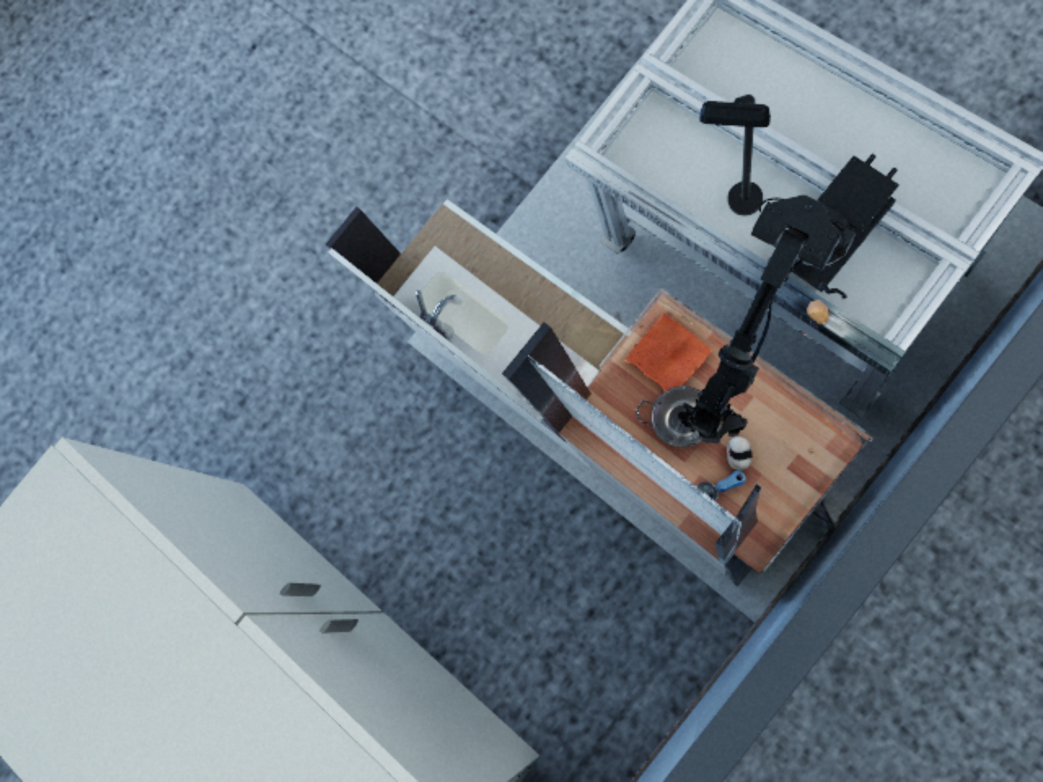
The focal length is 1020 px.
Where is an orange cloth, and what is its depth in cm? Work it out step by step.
Position in the image: (672, 341)
Edges: (644, 335), (692, 374)
Apparent span = √((692 - 644)² + (374 - 335)²) = 62 px
Physical span ≈ 10.2 cm
Distance = focal length × physical span / apparent span = 1020 × 10.2 / 62 = 167.8 cm
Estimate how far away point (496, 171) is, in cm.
243.2
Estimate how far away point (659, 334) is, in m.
1.683
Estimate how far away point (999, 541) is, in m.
2.055
